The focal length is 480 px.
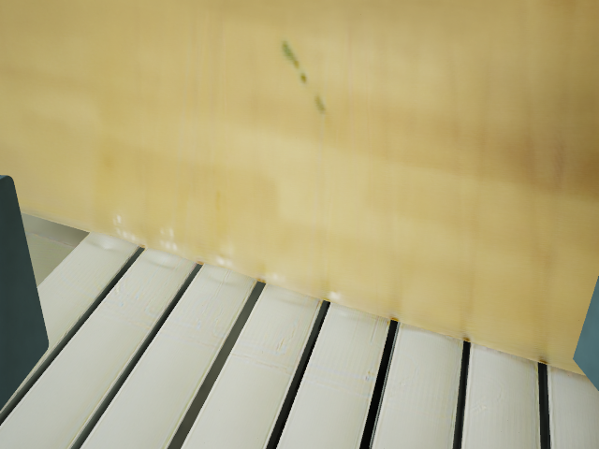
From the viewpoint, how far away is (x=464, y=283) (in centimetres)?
44.9

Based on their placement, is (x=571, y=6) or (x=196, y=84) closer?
(x=571, y=6)

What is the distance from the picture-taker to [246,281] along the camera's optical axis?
0.547 m

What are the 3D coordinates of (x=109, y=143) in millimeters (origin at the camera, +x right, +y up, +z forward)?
(-193, 82, 485)

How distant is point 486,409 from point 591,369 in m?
0.434

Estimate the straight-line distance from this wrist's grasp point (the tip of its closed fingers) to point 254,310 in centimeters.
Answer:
46.3

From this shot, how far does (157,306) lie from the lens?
0.519 m

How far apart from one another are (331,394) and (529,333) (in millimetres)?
200

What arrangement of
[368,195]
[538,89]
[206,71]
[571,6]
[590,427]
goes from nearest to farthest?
1. [571,6]
2. [538,89]
3. [206,71]
4. [368,195]
5. [590,427]

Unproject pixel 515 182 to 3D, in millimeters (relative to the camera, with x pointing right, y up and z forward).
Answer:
(165, 32, 365)

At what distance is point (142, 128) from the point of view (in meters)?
0.457

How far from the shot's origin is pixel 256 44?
36.2 centimetres

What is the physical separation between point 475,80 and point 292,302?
0.304m

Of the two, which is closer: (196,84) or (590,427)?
(196,84)

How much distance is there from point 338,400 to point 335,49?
1.017ft

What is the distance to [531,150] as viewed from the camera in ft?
1.130

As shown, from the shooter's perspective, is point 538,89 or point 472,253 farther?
point 472,253

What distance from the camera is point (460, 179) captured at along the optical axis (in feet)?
1.242

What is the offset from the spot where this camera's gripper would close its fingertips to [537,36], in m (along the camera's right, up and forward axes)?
(0.145, 0.124, 0.226)

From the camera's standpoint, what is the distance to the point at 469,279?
0.444 metres

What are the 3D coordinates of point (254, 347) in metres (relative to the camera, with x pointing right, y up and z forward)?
(-0.046, -0.125, 0.486)

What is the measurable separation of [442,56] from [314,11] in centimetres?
9.3

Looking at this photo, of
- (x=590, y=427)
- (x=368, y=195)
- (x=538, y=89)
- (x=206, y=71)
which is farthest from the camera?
(x=590, y=427)

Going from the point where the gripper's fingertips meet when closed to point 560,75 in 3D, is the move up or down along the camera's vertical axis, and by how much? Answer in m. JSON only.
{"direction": "up", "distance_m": 0.103}

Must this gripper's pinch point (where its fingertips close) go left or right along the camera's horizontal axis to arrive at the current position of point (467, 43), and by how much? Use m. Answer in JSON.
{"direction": "right", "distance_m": 0.108}

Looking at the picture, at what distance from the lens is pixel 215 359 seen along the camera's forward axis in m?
0.478

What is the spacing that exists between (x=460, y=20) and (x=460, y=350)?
333 millimetres
